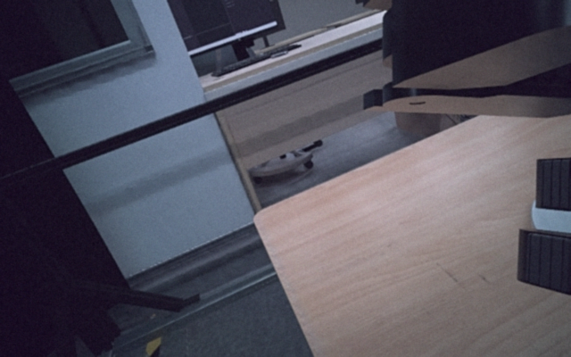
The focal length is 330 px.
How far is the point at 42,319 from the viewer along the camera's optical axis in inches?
47.05

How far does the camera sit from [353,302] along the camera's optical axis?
319mm

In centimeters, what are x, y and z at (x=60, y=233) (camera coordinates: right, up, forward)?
(-77.7, -18.9, 113.2)

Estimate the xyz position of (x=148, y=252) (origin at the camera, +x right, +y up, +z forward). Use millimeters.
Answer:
(-630, -339, 1510)

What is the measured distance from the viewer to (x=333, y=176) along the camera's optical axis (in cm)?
193.4

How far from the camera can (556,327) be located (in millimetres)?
241

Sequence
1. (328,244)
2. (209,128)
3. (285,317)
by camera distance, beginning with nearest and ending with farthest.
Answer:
(328,244) < (285,317) < (209,128)

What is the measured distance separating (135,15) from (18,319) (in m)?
1.135

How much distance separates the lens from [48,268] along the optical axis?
1017 mm

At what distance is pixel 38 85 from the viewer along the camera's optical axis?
1174 millimetres

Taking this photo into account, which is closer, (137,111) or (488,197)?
(488,197)

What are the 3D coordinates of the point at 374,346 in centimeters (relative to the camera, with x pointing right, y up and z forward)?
(7.4, -13.9, 27.2)

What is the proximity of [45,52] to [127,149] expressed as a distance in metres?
0.423

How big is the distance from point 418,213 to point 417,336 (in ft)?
0.574

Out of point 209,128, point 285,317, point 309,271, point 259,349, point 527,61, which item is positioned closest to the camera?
point 527,61

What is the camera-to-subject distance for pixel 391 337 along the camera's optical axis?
0.900ft

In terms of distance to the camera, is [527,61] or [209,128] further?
[209,128]

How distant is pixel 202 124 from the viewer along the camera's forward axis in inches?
54.74

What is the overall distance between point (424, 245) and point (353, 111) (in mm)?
1280

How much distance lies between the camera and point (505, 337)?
246 millimetres

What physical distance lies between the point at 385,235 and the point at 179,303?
3.481ft

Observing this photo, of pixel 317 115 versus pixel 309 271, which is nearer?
pixel 309 271

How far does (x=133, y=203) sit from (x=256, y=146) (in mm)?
585
